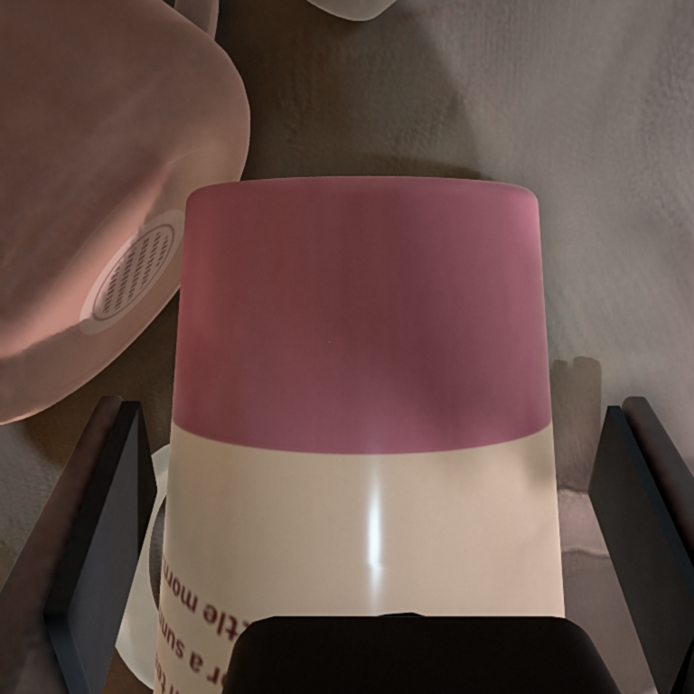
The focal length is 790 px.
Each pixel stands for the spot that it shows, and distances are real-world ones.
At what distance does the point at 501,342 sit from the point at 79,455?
0.066 metres

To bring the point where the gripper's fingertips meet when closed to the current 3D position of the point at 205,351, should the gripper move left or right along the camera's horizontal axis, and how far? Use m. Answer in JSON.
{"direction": "left", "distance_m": 0.026}

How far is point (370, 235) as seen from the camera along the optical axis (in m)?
0.110

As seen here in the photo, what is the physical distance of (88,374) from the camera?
0.515 ft

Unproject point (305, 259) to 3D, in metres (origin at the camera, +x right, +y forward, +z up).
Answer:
(-0.006, 0.112, 0.012)

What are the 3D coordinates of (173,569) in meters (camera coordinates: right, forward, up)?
(-0.028, 0.129, -0.037)

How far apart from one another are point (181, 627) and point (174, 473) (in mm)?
24

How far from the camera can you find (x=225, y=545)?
0.118 metres

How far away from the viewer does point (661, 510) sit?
0.112 metres

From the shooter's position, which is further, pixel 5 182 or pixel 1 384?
pixel 1 384

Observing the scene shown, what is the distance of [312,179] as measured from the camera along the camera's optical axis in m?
0.112

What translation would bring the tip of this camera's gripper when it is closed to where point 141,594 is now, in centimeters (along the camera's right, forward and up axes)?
(-5.1, 4.2, -3.9)

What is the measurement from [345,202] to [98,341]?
64mm

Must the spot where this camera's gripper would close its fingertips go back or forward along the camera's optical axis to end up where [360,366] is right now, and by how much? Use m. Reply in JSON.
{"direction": "back", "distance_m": 0.027}

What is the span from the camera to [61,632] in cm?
9.9

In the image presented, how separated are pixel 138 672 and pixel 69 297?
9.2cm

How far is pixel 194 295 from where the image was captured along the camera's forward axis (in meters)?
0.125

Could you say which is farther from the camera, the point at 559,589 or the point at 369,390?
the point at 559,589

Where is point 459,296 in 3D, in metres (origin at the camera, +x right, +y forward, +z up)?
(0.016, 0.114, 0.007)

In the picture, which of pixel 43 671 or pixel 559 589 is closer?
pixel 43 671

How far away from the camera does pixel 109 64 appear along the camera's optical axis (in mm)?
109

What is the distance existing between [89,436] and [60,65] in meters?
0.055

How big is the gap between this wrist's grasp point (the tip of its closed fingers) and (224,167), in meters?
0.058

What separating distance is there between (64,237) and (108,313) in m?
0.036

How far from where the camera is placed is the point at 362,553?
0.112 m
